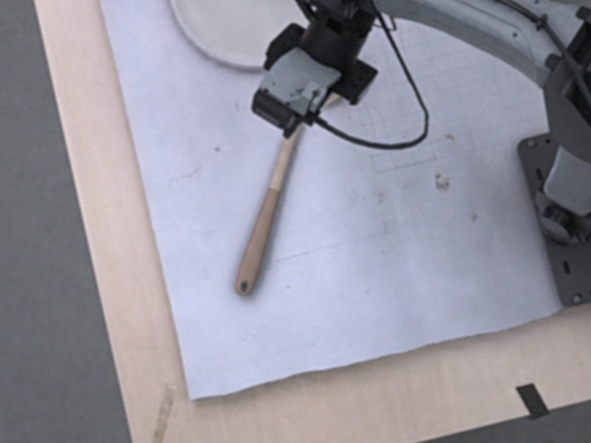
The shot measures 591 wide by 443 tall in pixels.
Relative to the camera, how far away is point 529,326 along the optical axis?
1.429 meters

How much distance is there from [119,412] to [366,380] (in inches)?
28.16

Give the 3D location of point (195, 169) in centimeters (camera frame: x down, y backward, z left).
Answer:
(-6.1, -143.2, 11.6)

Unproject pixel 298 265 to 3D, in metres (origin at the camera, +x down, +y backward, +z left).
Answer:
(0.051, -1.415, -0.004)

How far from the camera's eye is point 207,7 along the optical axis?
4.767 ft

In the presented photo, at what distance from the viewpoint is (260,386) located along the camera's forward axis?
4.631ft

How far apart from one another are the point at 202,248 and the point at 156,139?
0.140m

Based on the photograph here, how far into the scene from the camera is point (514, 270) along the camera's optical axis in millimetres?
1419

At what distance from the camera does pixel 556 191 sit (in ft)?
4.120

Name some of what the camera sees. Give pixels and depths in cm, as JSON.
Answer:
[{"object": "ladle", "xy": [250, 271], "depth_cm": 139.5}]

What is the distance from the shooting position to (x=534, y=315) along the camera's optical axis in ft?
4.631

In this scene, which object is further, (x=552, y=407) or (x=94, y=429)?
(x=94, y=429)

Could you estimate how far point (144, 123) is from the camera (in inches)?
56.69

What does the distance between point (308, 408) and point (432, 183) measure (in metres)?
0.295

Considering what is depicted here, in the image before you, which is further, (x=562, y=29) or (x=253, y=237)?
(x=253, y=237)

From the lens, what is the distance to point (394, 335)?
1404 mm

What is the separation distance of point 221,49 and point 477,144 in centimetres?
31.8
